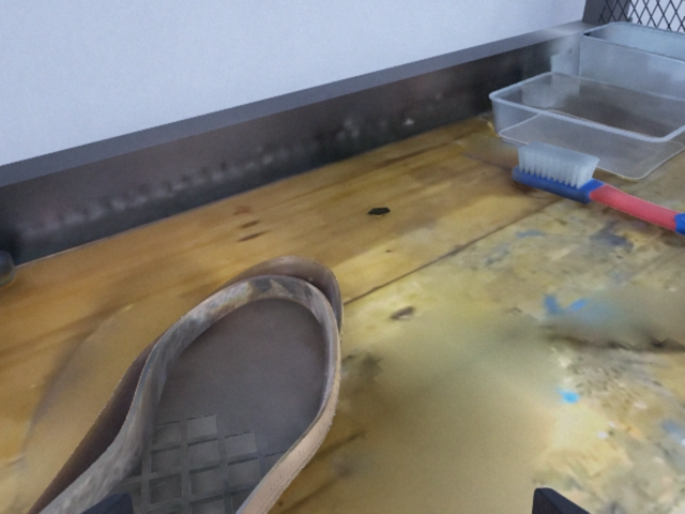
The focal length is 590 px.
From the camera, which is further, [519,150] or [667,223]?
[519,150]

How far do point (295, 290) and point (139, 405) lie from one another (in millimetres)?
112

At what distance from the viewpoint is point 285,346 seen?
0.308m

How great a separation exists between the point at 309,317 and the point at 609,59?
485mm

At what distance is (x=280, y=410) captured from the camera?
0.270 m

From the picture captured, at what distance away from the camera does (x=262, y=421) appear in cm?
26.4

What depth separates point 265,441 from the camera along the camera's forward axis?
254 millimetres

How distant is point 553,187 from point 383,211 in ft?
0.479

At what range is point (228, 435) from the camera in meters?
0.257

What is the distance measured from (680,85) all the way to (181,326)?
525 mm

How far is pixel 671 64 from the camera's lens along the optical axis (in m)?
0.567

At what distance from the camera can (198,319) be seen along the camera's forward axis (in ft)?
1.038

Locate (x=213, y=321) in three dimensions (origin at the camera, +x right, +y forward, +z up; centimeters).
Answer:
(-7.1, 32.5, -3.6)

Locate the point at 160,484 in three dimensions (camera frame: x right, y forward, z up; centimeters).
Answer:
(-7.4, 23.9, -9.2)

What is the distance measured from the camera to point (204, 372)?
291 mm

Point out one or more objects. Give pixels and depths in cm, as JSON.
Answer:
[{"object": "red blue scrub brush", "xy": [549, 169], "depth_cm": 48.9}]

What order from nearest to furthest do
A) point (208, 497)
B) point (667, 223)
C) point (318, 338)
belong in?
point (208, 497), point (318, 338), point (667, 223)

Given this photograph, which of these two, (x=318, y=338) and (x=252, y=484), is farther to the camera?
(x=318, y=338)
